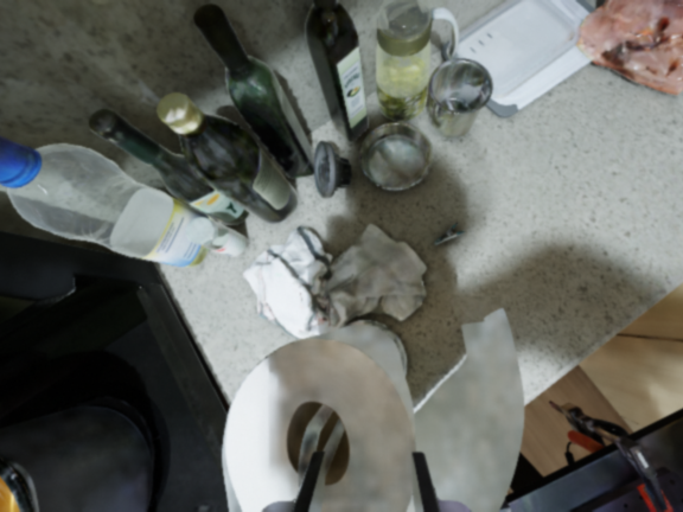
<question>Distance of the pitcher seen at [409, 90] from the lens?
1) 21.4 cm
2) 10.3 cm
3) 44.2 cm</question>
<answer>3</answer>
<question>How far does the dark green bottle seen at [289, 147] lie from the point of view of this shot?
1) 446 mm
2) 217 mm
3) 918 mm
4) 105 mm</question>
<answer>1</answer>
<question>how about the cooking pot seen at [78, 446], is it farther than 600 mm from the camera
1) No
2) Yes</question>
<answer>1</answer>
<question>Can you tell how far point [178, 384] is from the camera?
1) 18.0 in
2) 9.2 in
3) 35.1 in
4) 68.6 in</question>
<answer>1</answer>
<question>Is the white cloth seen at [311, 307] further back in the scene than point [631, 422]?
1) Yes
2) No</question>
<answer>2</answer>
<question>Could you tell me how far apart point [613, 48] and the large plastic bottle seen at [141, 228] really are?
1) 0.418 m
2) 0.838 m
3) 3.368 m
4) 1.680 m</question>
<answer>2</answer>
